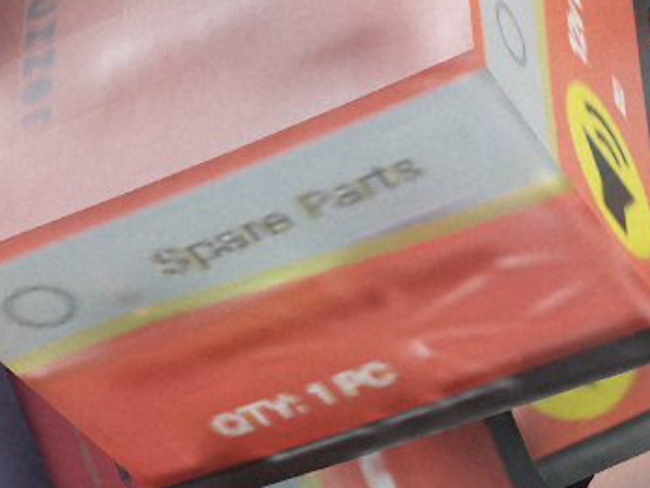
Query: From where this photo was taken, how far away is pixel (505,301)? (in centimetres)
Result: Maybe 19.9 centimeters.
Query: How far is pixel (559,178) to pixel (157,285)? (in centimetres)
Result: 3.6 centimeters or so.
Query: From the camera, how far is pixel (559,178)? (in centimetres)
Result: Somewhere near 18.7 centimeters.
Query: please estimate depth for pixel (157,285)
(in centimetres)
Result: Its depth is about 19.7 centimeters.
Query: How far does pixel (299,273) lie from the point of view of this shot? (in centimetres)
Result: The depth is 19.6 centimeters.
